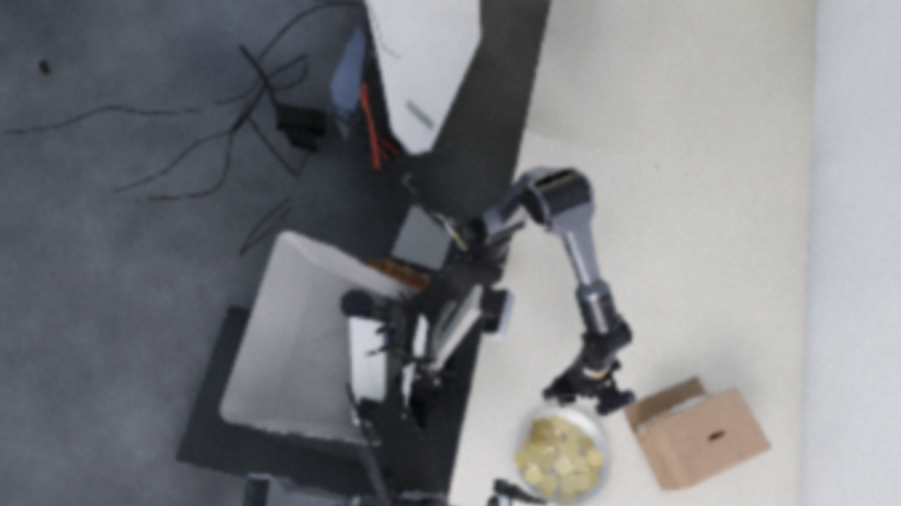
* **width across the brown cardboard box at pixel x=678, y=459:** 0.22 metres
* **the brown cardboard box at pixel x=678, y=459 to the silver metal plate at pixel x=587, y=430 straight line:** 0.18 metres
